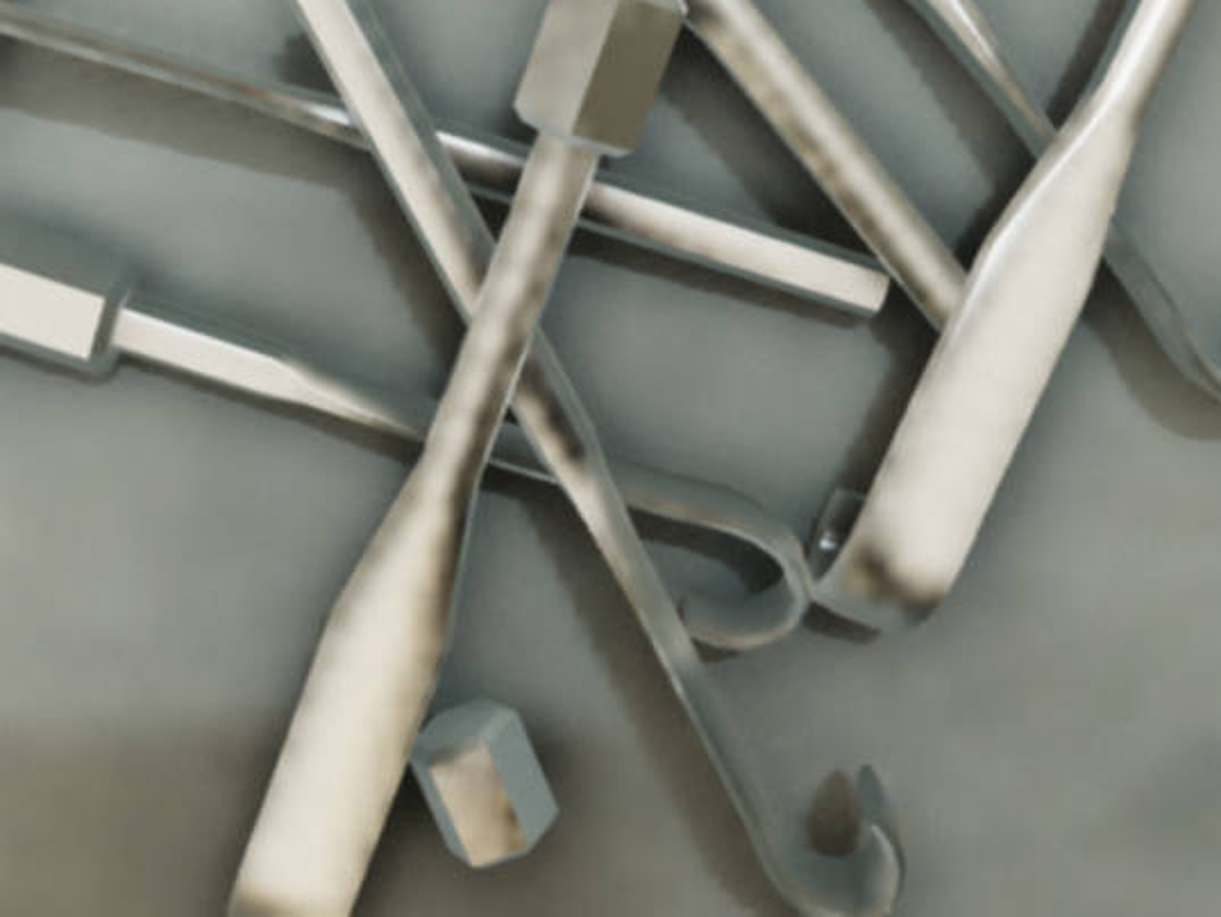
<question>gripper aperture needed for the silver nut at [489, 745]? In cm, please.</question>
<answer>1.1 cm</answer>
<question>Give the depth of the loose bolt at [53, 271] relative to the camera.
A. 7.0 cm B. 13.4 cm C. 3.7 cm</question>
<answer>B.</answer>
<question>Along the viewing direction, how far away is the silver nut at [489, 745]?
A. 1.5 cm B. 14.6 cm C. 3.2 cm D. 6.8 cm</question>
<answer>B.</answer>
